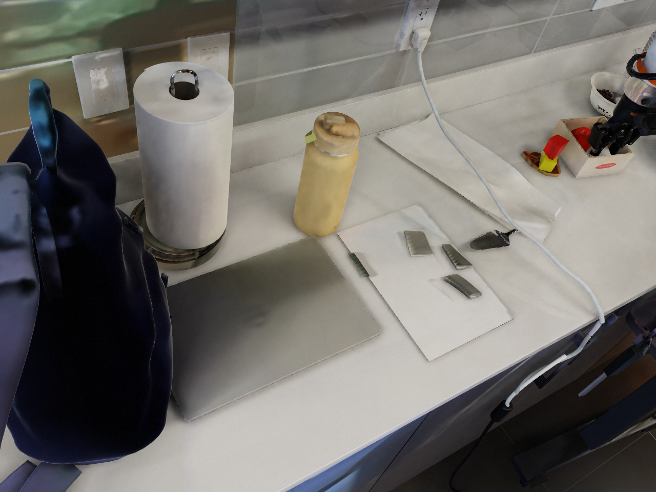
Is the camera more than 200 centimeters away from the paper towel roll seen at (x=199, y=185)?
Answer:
No.
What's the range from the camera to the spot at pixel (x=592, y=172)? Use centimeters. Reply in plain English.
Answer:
Roughly 137.1 centimeters.
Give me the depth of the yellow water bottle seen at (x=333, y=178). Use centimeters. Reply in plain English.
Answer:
Looks like 100.6 centimeters.
